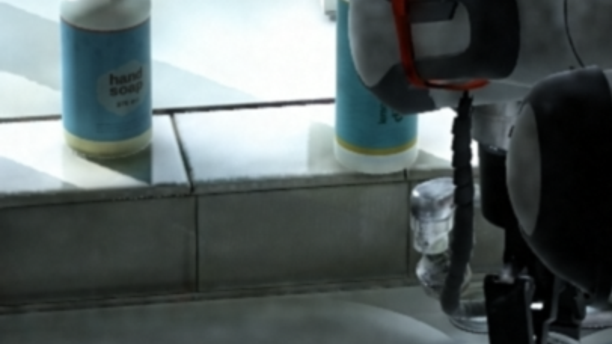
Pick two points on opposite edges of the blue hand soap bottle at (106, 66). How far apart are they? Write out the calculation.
Physical size ≈ 6.5 cm
Opposite edges: (60, 67), (152, 66)
Size in pixels = √((152 − 60)² + (67 − 66)²) = 92 px
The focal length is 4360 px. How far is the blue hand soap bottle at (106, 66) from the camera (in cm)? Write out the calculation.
Distance = focal length × physical size / size in pixels = 4360 × 6.5 / 92 = 308.0 cm
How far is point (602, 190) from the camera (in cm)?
219.7
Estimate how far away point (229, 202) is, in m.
3.13
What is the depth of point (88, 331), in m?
3.12
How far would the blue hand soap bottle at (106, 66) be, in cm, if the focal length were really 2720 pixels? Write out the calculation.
Distance = focal length × physical size / size in pixels = 2720 × 6.5 / 92 = 192.2 cm
